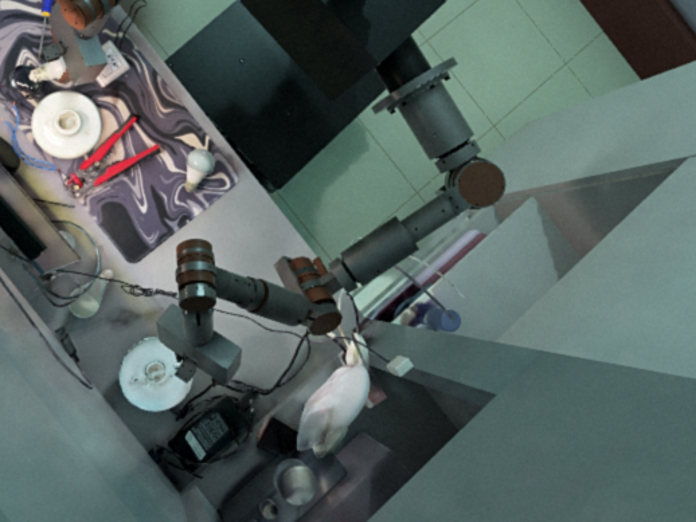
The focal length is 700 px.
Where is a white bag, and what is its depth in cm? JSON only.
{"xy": [350, 383], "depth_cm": 128.2}
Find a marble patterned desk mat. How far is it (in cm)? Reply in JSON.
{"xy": [157, 185], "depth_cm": 146.9}
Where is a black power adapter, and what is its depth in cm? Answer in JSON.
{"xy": [198, 448], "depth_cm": 138.3}
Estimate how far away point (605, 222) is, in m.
1.524
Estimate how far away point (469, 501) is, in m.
0.746
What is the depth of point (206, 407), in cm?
143.4
